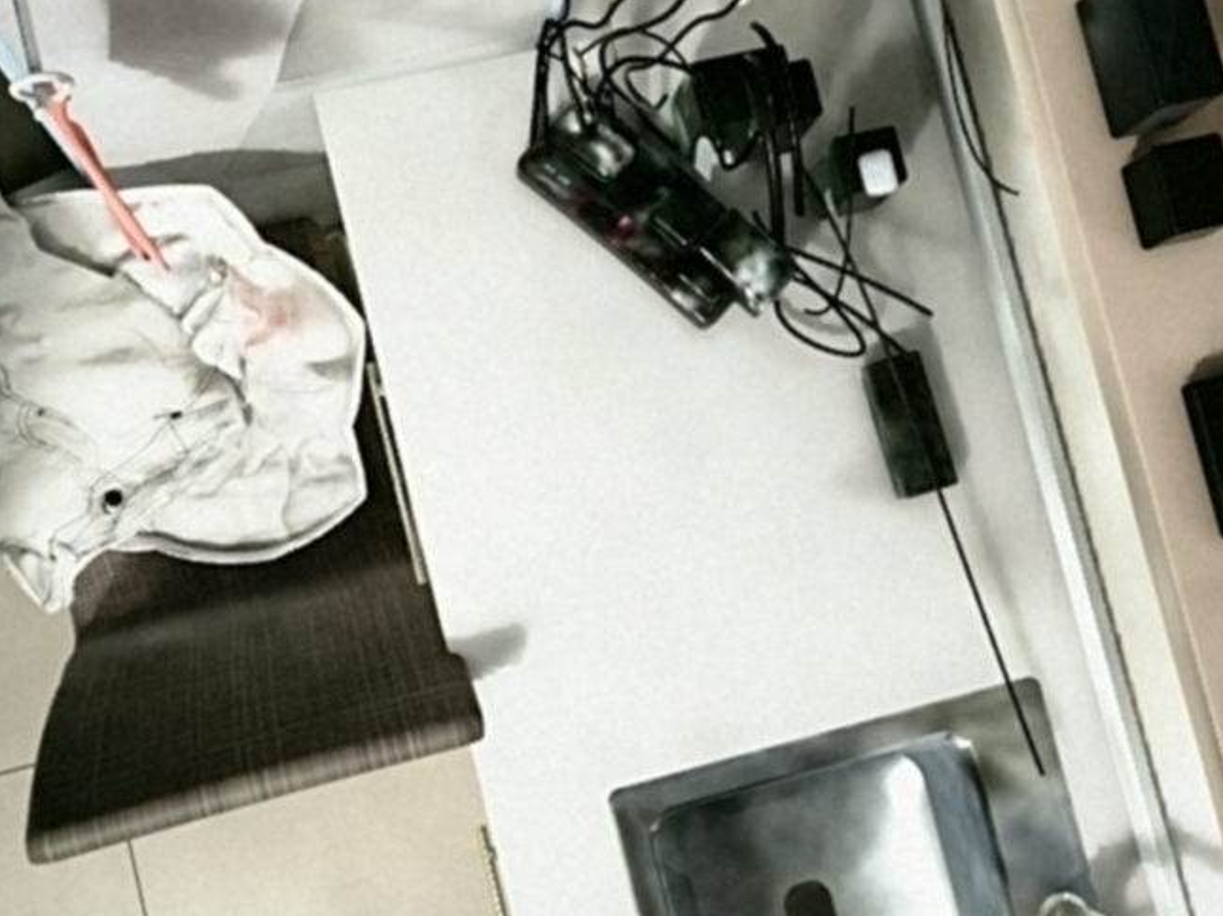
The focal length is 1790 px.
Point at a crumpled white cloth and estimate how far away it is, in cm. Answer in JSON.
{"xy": [76, 404], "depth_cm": 170.2}
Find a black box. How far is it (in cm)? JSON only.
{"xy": [1136, 6], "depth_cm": 136.3}
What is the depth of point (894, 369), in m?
1.628
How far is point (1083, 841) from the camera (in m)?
1.668
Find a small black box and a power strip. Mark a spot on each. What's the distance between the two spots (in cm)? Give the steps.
Small black box: pixel (1193, 195), depth ≈ 138.7 cm
Power strip: pixel (729, 258), depth ≈ 160.5 cm
Difference in the image plane ≈ 35.4 cm
Depth difference = 160.5 - 138.7 = 21.8 cm
Straight-line distance = √(difference in the image plane² + depth difference²) = √(35.4² + 21.8²) = 41.6 cm
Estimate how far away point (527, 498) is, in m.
1.630
